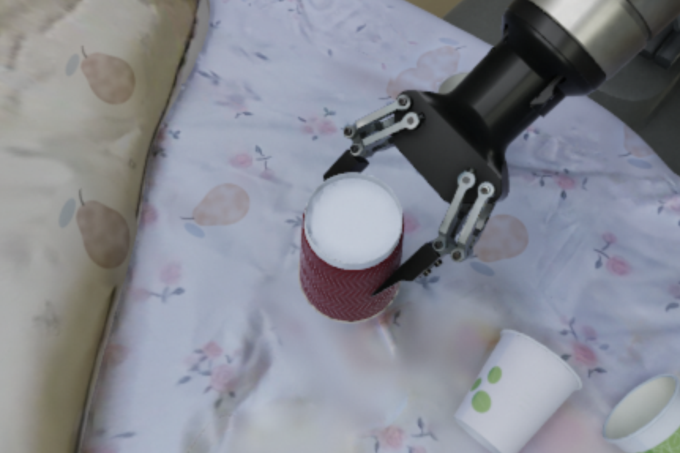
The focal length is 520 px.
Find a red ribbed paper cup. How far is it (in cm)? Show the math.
Location: (333, 248)
Endpoints: (301, 244), (402, 251)
Apparent size = sqrt((402 - 301)^2 + (251 - 244)^2) = 101 px
True size ≈ 6.6 cm
Depth = focal length * true size / apparent size = 520 * 6.6 / 101 = 34.0 cm
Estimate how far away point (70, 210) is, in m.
0.442
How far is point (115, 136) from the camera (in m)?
0.494
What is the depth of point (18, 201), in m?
0.444
